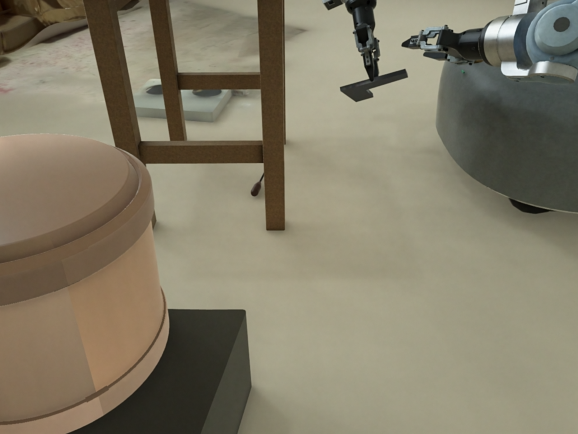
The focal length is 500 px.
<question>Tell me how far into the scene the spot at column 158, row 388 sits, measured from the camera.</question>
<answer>Roughly 19.5 in from the viewpoint.</answer>
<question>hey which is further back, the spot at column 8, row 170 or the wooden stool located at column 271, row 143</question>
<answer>The more distant is the wooden stool located at column 271, row 143.</answer>
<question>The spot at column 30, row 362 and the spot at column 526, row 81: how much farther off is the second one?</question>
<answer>Roughly 13.9 in farther from the camera.</answer>
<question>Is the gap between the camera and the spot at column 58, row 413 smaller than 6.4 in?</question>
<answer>No.</answer>
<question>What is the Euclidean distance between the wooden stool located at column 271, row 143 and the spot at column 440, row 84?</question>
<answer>I'd say 19.7 in.</answer>
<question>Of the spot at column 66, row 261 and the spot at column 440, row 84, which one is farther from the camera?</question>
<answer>The spot at column 440, row 84, it's more distant.</answer>
